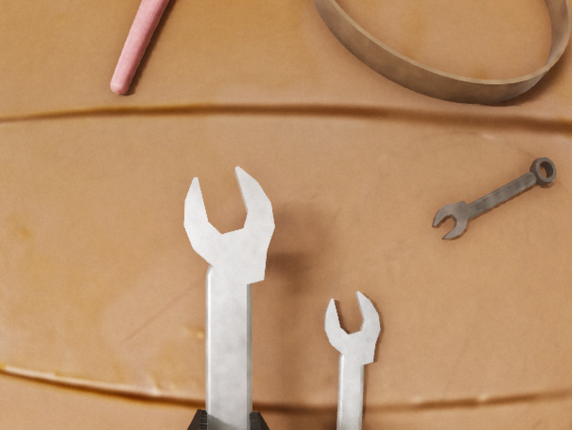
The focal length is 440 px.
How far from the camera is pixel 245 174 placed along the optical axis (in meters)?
0.157

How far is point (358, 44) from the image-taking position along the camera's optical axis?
20.5cm

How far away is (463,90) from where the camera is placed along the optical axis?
198mm

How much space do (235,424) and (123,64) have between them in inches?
6.97

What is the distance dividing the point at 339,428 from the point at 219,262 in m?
0.091

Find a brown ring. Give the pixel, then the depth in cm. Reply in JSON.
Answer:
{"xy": [375, 60], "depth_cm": 20.6}

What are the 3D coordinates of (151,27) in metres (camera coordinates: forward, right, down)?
(0.214, -0.070, -0.101)

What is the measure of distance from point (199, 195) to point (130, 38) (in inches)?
4.55

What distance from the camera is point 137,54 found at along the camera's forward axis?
0.209m

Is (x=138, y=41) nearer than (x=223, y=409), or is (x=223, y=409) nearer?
(x=223, y=409)

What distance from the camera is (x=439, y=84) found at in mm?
199

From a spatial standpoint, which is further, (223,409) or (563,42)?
(563,42)

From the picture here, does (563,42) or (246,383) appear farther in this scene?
(563,42)

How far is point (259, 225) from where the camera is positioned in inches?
6.06

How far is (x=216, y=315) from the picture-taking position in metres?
0.146

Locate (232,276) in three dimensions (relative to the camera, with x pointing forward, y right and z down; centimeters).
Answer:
(14.9, -1.8, 2.1)

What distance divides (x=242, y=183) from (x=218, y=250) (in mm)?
25

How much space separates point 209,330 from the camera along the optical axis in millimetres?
145
